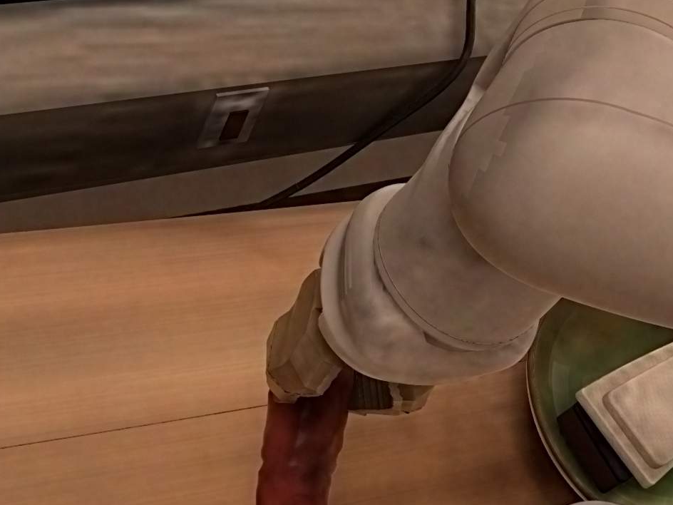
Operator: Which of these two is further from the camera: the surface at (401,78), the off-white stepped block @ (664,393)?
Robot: It's the surface at (401,78).
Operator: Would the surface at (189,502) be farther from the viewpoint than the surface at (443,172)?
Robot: yes
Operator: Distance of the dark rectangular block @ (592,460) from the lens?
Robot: It's roughly 72.9 centimetres from the lens.
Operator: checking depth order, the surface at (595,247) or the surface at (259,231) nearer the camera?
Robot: That would be the surface at (595,247).
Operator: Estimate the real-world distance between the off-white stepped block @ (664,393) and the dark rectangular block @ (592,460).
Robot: Roughly 6.7 centimetres.
